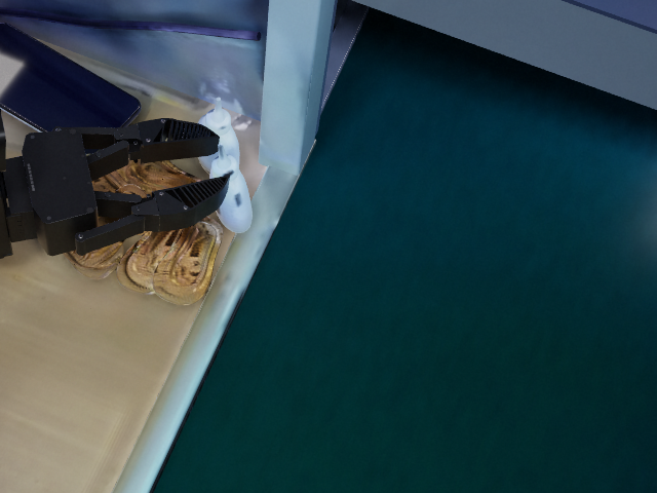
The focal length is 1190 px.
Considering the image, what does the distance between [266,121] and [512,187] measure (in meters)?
0.23

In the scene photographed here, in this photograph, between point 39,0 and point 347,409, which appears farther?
point 39,0

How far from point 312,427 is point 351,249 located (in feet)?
0.54

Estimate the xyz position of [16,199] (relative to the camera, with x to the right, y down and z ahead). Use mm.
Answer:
(-233, -35, 891)

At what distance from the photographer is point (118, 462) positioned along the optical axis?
0.92 metres

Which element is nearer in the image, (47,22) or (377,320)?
(377,320)

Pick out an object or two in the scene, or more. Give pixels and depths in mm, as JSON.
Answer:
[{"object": "sole", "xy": [204, 242], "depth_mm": 996}]

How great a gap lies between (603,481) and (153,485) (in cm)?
35.4

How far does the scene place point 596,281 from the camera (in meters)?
1.03

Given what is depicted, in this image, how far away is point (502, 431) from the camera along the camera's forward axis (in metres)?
0.96

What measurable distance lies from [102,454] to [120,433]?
0.02 m

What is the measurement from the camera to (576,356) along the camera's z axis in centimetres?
99.3

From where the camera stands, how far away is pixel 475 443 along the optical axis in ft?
3.12

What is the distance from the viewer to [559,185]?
106.8 cm

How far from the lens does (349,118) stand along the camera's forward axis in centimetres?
108.1

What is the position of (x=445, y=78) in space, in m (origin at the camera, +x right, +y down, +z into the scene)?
(0.109, -0.157, 1.110)

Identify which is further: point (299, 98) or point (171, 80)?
point (171, 80)

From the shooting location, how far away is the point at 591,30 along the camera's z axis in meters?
0.81
